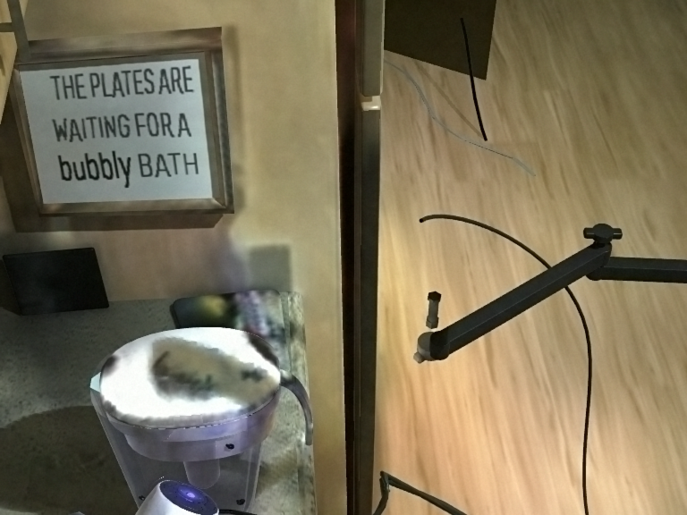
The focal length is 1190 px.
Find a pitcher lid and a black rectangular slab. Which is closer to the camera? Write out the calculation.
Pitcher lid: pixel (164, 379), depth ≈ 140.0 cm
Black rectangular slab: pixel (46, 280), depth ≈ 179.9 cm
Depths: 140.0 < 179.9
Closer: pitcher lid
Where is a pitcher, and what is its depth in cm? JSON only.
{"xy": [250, 436], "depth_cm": 142.2}
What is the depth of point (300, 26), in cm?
154.7
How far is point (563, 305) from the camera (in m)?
3.063
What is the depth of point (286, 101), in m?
1.628
